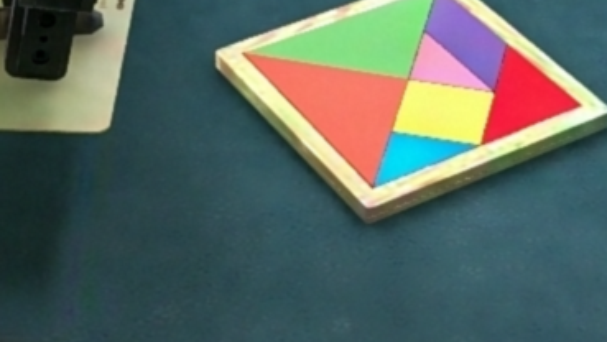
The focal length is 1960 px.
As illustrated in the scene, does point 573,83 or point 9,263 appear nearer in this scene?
point 9,263

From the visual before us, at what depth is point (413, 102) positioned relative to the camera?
0.792m

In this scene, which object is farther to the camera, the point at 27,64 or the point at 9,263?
the point at 9,263

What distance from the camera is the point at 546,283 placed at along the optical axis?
0.722m

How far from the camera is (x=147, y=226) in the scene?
2.445 ft

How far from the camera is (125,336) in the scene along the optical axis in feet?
2.293

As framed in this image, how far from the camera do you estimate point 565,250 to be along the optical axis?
0.736 m

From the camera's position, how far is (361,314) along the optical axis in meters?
0.708

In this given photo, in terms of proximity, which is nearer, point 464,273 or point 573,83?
point 464,273

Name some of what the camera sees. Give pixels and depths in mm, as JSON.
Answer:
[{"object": "wooden tangram puzzle", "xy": [502, 152], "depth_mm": 768}]

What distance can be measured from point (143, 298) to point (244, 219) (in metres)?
0.057

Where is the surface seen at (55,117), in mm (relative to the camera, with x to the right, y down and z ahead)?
(-86, -19, 682)

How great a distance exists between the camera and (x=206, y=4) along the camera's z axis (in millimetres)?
860

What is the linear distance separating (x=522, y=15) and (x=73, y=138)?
0.683 ft

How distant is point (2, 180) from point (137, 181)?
0.053 metres

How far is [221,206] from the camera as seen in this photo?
754 mm

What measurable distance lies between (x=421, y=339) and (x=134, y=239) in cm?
11.9

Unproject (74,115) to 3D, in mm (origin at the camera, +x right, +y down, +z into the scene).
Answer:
(-80, -19, 682)
